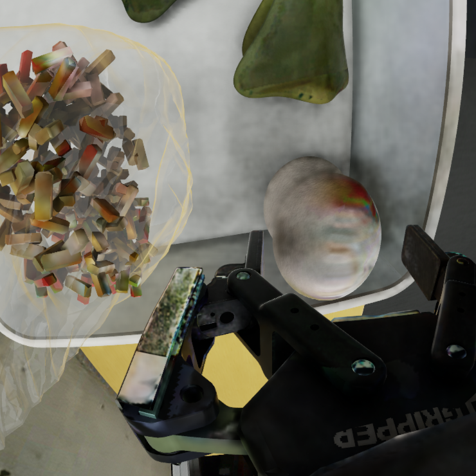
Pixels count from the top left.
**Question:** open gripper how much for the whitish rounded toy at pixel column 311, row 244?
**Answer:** 58mm.

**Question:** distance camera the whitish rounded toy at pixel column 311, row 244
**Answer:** 155mm.

